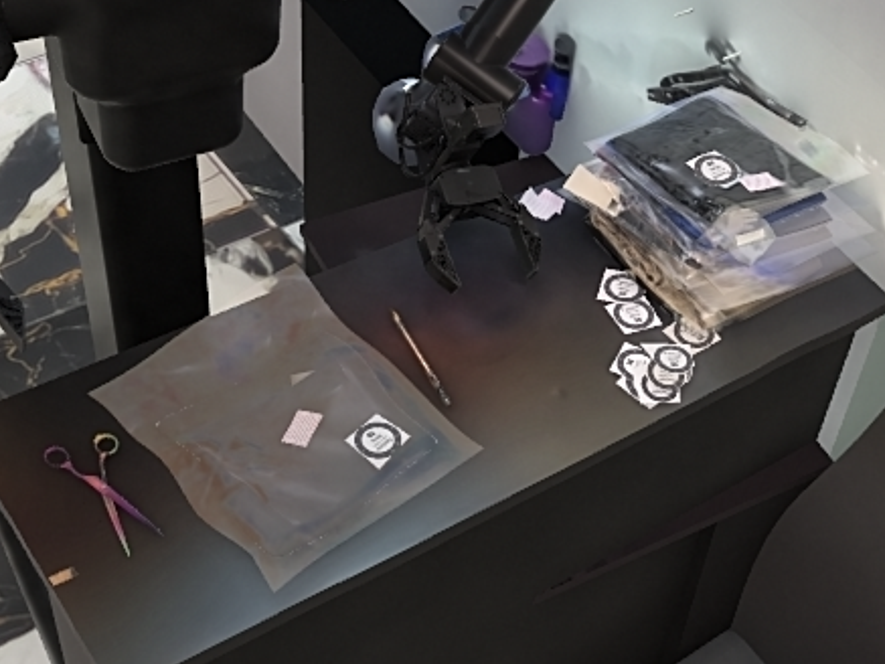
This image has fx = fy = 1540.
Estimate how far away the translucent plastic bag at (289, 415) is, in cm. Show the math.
Physical size ≈ 28.1 cm
Edge pixels: (192, 505), (369, 344)
Size in pixels = √((369 − 192)² + (505 − 344)²) = 239 px
Depth = focal length × physical size ÷ size in pixels = 1540 × 28.1 ÷ 239 = 181.1 cm
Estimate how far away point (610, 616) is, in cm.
222.2
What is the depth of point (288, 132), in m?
3.579
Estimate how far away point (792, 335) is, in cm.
194.9
